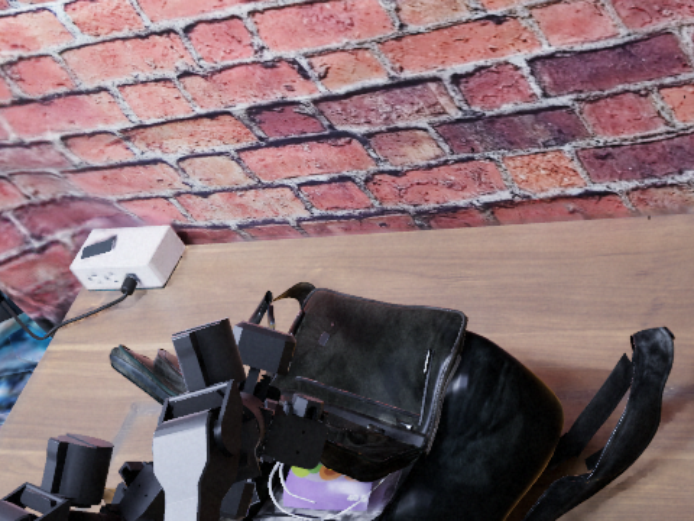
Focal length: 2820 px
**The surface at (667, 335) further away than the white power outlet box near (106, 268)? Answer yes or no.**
No

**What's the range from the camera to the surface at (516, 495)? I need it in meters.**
About 2.95m

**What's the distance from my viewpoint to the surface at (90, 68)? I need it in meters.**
About 3.38m

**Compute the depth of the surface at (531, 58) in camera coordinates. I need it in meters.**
About 3.10m

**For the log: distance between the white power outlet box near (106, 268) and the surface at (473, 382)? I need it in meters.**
About 0.83m

